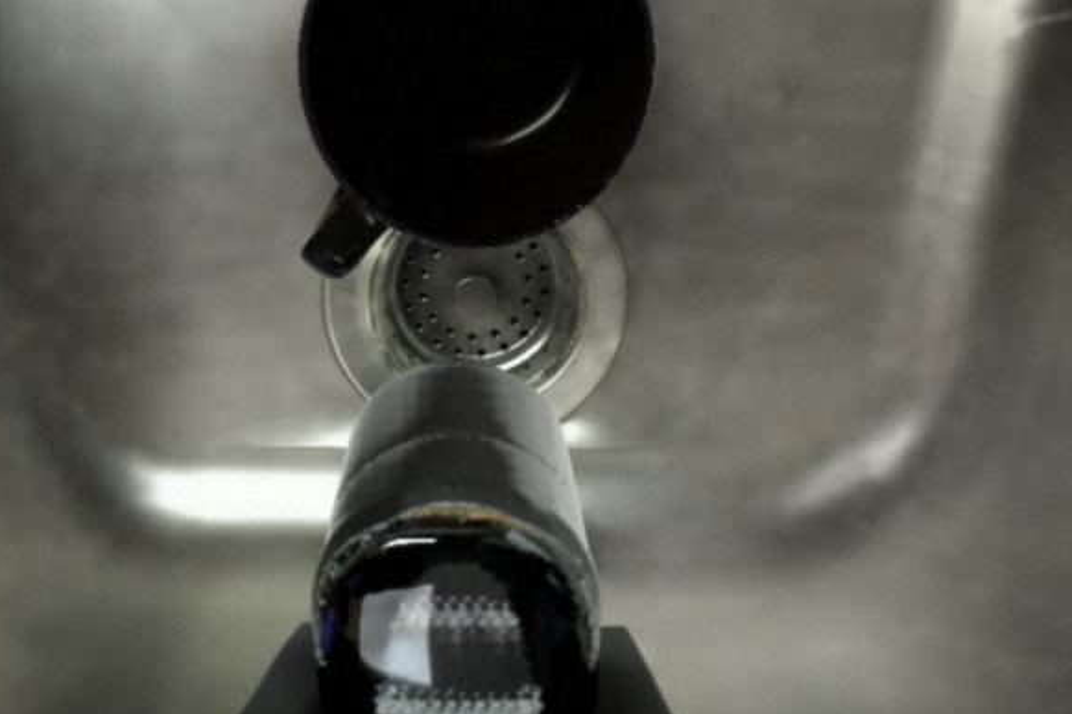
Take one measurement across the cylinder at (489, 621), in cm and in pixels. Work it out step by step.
Physical size: about 2.2 cm
Endpoints: (311, 621), (599, 621)
Size in pixels = 599 - 311 = 288 px
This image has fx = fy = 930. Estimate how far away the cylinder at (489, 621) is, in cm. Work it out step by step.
Depth = focal length * physical size / size in pixels = 930 * 2.2 / 288 = 7.1 cm
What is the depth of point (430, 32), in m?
0.313
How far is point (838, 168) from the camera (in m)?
0.338
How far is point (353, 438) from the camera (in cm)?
8.9
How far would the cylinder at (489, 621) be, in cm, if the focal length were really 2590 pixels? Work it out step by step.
Depth = focal length * physical size / size in pixels = 2590 * 2.2 / 288 = 19.8 cm
